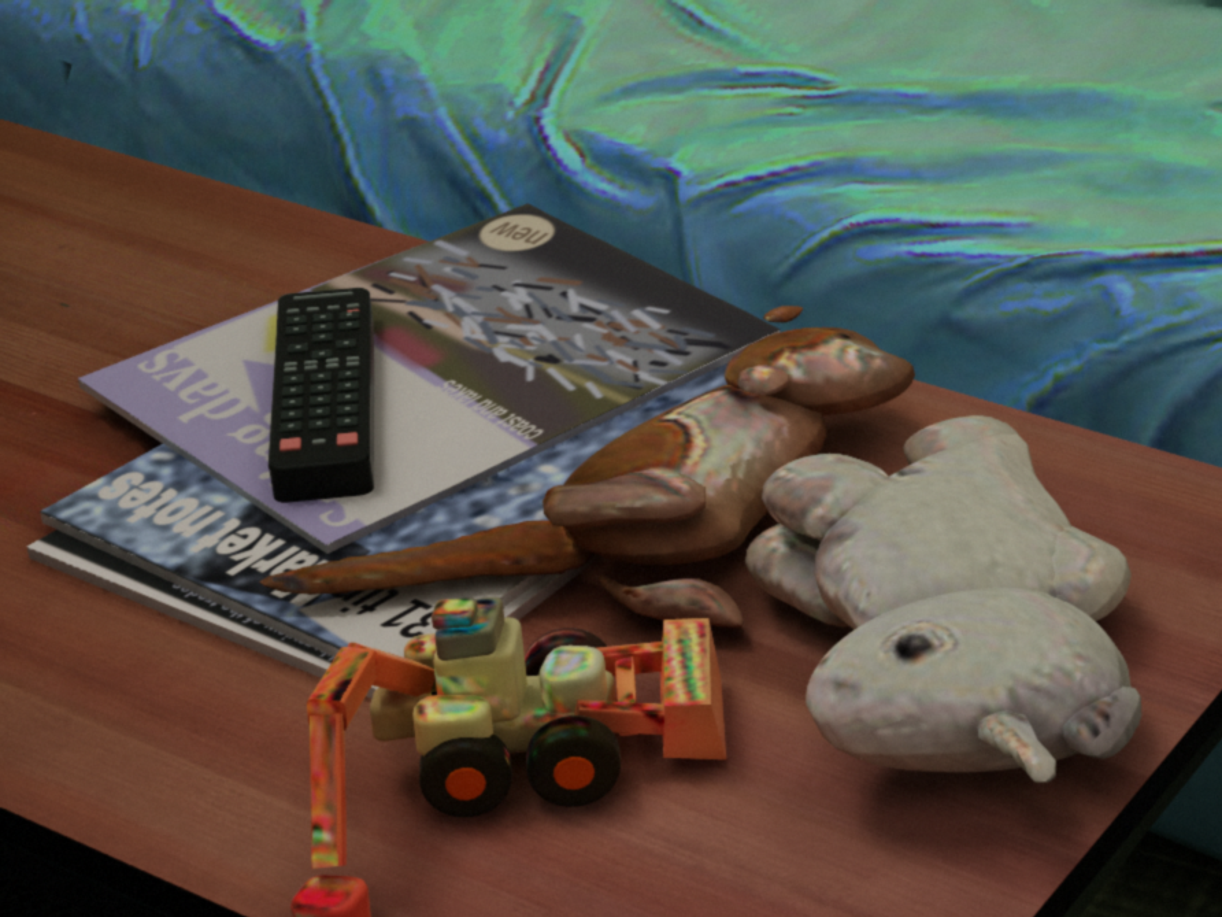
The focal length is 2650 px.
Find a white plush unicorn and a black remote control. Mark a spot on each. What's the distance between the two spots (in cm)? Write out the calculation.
White plush unicorn: pixel (966, 628), depth ≈ 94.4 cm
Black remote control: pixel (313, 333), depth ≈ 121.5 cm
Gap in the image plane ≈ 31.7 cm
Depth gap = 121.5 - 94.4 = 27.1 cm
Straight-line distance = √(gap in the image plane² + depth gap²) = √(31.7² + 27.1²) = 41.7 cm
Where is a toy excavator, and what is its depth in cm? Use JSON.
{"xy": [487, 707], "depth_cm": 95.9}
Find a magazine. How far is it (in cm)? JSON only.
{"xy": [603, 321], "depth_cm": 125.9}
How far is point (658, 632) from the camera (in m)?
1.072
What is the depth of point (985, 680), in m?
0.934
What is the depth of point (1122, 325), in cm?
136.6
